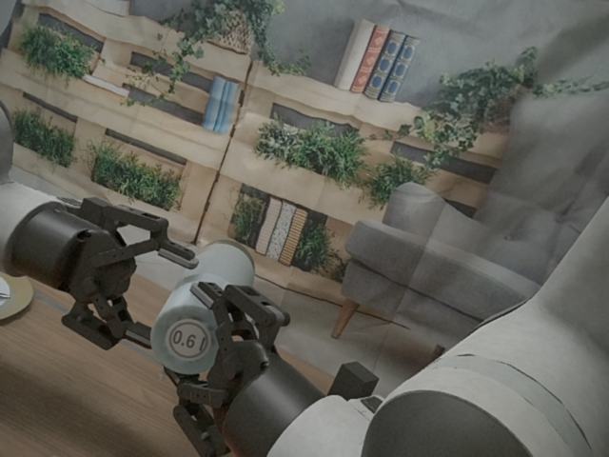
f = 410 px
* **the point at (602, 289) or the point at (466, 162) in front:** the point at (602, 289)
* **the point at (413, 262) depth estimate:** 84.8 centimeters
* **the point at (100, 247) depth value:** 41.5 centimeters
